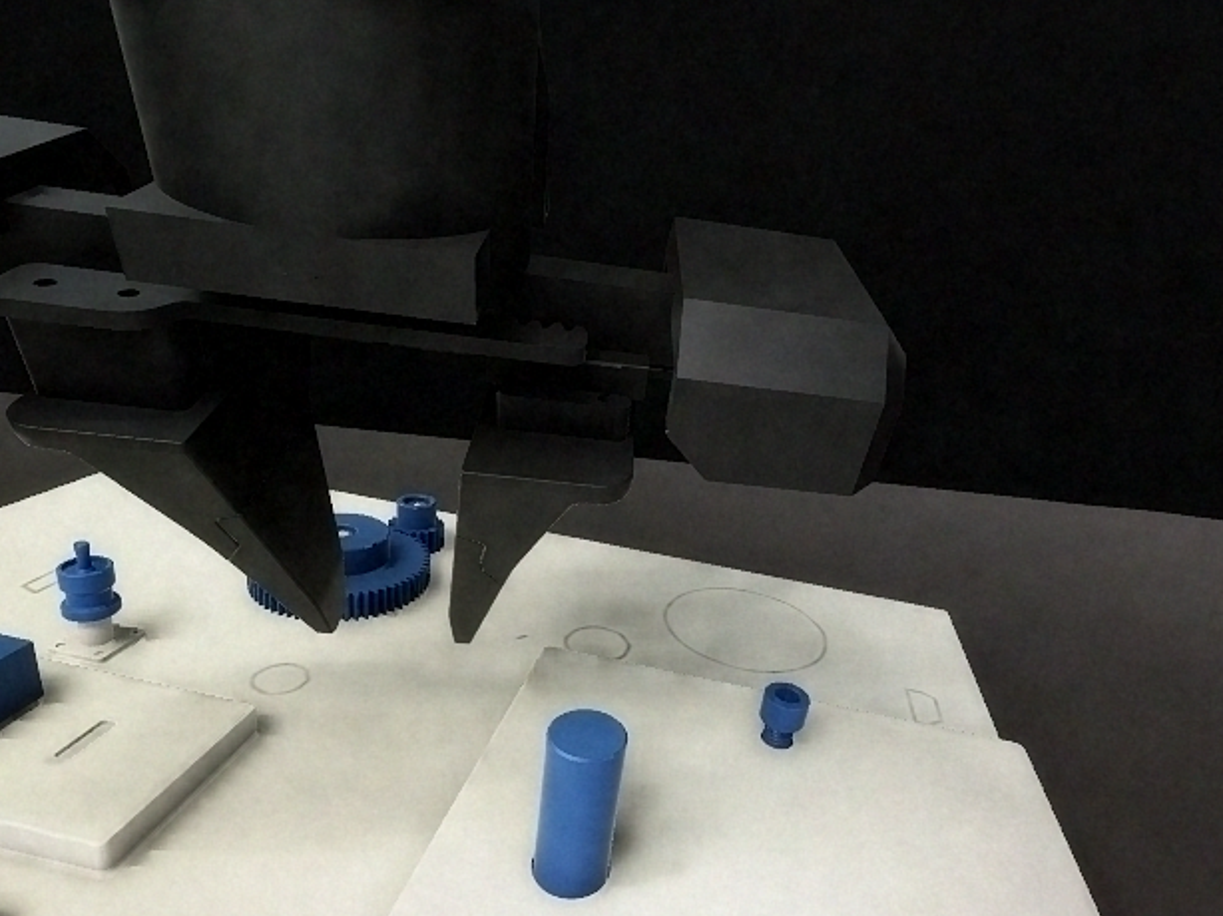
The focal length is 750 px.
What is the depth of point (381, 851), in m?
0.17
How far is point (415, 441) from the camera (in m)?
0.46
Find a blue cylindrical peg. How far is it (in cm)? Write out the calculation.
Location: (586, 799)
Edges: (568, 899), (590, 709)
Apparent size = sqrt((590 - 568)^2 + (899 - 709)^2) = 191 px
Real size ≈ 3.9 cm
Depth = focal length * real size / apparent size = 750 * 3.9 / 191 = 15.3 cm
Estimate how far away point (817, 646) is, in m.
0.29
